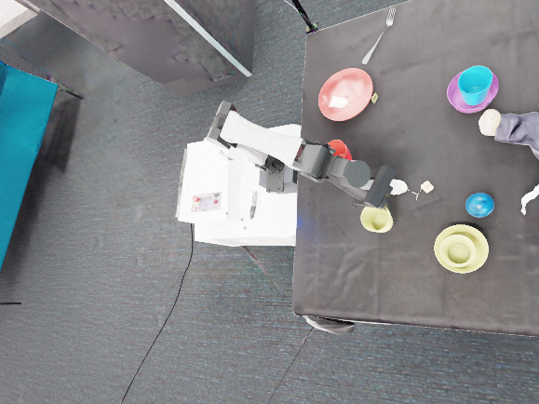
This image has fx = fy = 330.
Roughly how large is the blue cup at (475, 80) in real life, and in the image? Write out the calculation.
Actual size ≈ 9.6 cm
Edges: (475, 66), (475, 105)
Apparent size = 105 - 66 = 39 px
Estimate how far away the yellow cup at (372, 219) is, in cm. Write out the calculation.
Actual size ≈ 8.1 cm
Edges: (361, 220), (392, 218)
Apparent size = √((392 - 361)² + (220 - 218)²) = 31 px
Depth = focal length · actual size / apparent size = 330 · 8.1 / 31 = 86.2 cm
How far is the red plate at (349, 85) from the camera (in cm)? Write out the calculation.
Actual size ≈ 18.3 cm
Edges: (324, 115), (366, 73)
Apparent size = √((366 - 324)² + (115 - 73)²) = 59 px
Depth = focal length · actual size / apparent size = 330 · 18.3 / 59 = 102.4 cm
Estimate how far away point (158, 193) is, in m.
2.314
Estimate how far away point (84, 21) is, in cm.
167.9
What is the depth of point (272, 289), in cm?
175.1
